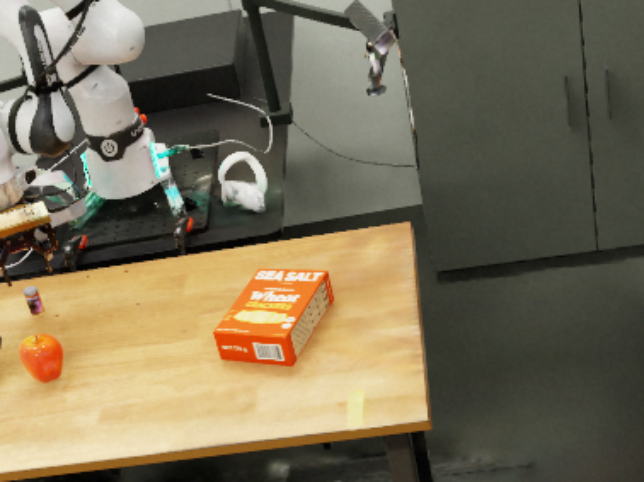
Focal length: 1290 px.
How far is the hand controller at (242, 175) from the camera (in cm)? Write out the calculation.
Actual span ≈ 11.1 cm
Endpoints: (242, 151), (242, 204)
Apparent span = 204 − 151 = 53 px
Distance = focal length × actual span / apparent span = 1290 × 11.1 / 53 = 270.2 cm
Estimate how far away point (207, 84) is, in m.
3.081
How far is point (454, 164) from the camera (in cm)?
343.6
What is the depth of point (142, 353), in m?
2.280
